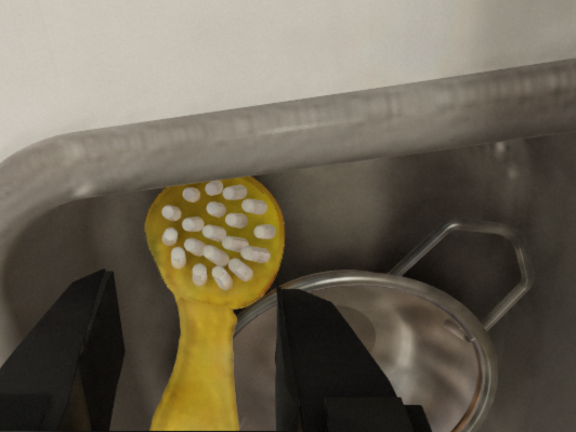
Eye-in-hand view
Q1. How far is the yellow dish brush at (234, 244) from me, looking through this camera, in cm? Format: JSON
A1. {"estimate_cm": 14.2}

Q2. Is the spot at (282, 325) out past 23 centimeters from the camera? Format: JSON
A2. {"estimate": false}

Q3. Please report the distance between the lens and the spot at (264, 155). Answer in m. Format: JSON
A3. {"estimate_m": 0.100}

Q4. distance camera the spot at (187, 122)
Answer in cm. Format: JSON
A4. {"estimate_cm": 10.0}

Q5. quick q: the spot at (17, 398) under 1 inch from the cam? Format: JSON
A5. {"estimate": false}

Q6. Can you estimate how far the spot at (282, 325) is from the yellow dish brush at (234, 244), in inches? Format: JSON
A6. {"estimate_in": 2.0}

